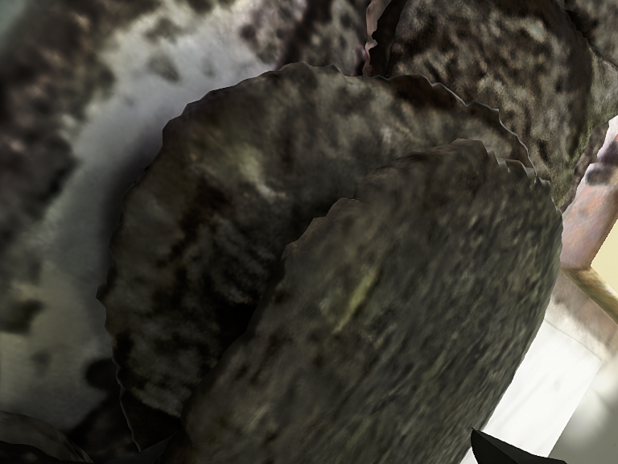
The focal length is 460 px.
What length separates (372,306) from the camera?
0.127 meters

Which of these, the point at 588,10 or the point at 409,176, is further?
the point at 588,10

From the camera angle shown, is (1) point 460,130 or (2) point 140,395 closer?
(2) point 140,395

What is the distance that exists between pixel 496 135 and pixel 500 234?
0.062 metres

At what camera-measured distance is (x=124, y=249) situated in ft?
0.497

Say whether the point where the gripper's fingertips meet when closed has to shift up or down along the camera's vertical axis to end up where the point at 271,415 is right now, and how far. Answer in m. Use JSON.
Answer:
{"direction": "up", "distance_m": 0.018}

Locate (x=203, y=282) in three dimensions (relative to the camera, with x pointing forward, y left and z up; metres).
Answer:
(0.166, 0.038, -0.018)

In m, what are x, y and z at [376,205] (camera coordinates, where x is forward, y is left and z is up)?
(0.120, -0.017, 0.007)

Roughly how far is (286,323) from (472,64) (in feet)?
0.581

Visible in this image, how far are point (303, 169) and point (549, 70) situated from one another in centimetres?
17.3

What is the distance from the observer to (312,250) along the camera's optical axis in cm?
11.1

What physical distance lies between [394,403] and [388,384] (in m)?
0.017

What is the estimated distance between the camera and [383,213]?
0.396 ft

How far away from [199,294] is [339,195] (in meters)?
0.064

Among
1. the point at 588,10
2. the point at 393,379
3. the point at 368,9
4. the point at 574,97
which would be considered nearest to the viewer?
the point at 393,379

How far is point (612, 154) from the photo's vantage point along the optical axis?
0.371m

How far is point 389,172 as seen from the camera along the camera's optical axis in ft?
0.404

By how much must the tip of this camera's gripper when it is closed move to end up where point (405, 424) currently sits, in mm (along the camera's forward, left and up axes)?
(17, -30, -7)

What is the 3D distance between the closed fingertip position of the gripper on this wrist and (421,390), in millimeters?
38

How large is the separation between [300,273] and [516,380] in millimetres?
355

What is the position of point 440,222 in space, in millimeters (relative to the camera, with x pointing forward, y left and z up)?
(133, -38, 3)

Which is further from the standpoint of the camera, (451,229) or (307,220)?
(307,220)

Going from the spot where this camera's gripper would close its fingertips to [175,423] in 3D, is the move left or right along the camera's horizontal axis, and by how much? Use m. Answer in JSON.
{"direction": "left", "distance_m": 0.059}

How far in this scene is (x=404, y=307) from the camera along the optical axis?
13.7 centimetres

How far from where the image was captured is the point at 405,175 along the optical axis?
0.401ft

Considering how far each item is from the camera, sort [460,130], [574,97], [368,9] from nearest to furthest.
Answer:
[460,130] < [368,9] < [574,97]

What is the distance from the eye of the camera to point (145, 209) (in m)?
0.150
